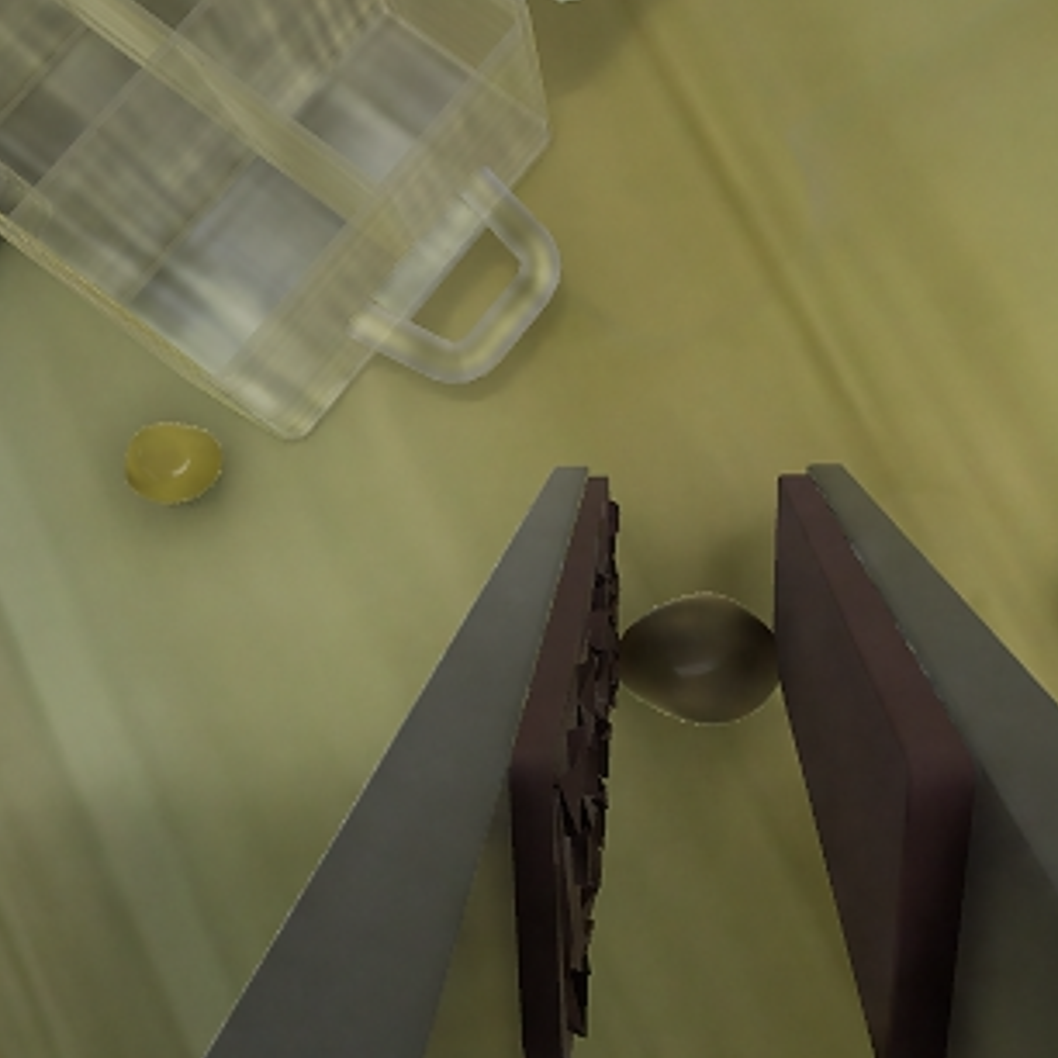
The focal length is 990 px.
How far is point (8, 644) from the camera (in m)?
0.14
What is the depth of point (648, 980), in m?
0.13
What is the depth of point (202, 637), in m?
0.14
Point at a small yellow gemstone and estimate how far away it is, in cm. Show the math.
Location: (184, 451)
Endpoints: (172, 426), (172, 501)
Span in pixels = 501 − 426 = 75 px
Physical span ≈ 1.0 cm
Distance from the camera = focal length × physical span ÷ span in pixels = 990 × 1.0 ÷ 75 = 13.2 cm
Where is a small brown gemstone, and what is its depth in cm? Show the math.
Location: (731, 655)
Endpoints: (698, 594), (698, 725)
Span in pixels = 725 − 594 = 131 px
Physical span ≈ 1.3 cm
Distance from the camera = focal length × physical span ÷ span in pixels = 990 × 1.3 ÷ 131 = 9.8 cm
